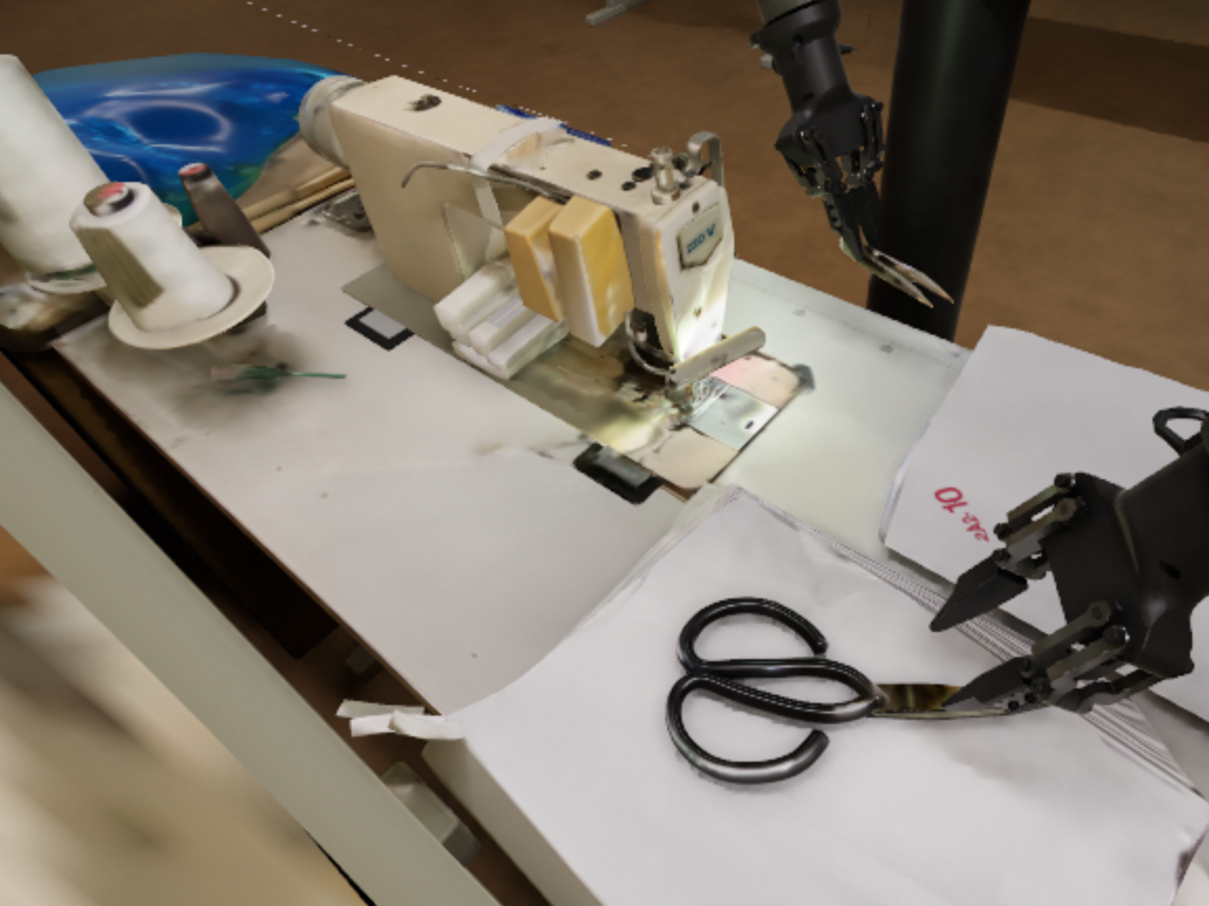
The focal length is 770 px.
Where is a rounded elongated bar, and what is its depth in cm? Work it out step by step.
Pixel: (710, 360)
Endpoints: (665, 383), (764, 332)
Span in the image = √((764 - 665)² + (383 - 332)²) = 111 px
Actual span ≈ 8.8 cm
Depth = focal length · actual span / span in the image = 770 · 8.8 / 111 = 61.0 cm
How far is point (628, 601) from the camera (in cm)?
50.4
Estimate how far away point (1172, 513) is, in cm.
29.3
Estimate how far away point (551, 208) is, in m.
0.573
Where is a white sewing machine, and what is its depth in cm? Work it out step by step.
Pixel: (413, 147)
Endpoints: (326, 101), (794, 395)
Span in the image = √((794 - 326)² + (395 - 101)²) = 553 px
Actual span ≈ 51.8 cm
Depth = focal length · actual span / span in the image = 770 · 51.8 / 553 = 72.1 cm
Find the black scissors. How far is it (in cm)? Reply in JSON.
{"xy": [927, 699], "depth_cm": 43.5}
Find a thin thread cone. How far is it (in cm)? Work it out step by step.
Pixel: (137, 266)
Endpoints: (109, 287), (179, 227)
Span in the image = √((179 - 109)² + (287 - 227)²) = 92 px
Actual span ≈ 7.0 cm
Depth = focal length · actual span / span in the image = 770 · 7.0 / 92 = 58.6 cm
